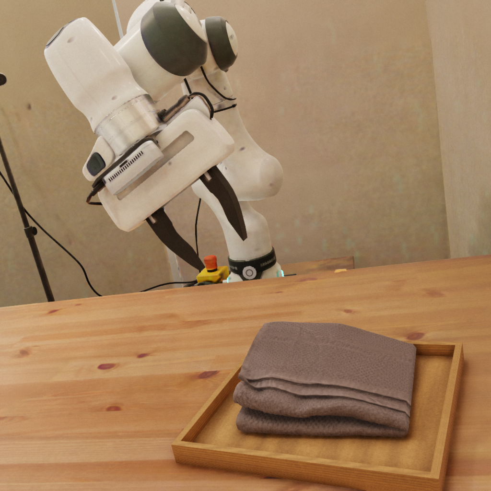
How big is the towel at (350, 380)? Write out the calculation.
Real size ≈ 20.5 cm
Endpoints: (238, 375), (413, 383)
Size in pixels = √((413 - 238)² + (383 - 375)²) = 175 px
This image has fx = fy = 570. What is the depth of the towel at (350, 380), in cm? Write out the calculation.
Distance = focal length · real size / size in pixels = 570 · 20.5 / 175 = 66.8 cm
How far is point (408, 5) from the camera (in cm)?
155.9
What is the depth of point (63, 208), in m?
1.821
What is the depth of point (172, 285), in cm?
197.9
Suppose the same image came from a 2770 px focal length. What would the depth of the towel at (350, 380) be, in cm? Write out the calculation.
Distance = focal length · real size / size in pixels = 2770 · 20.5 / 175 = 324.5 cm
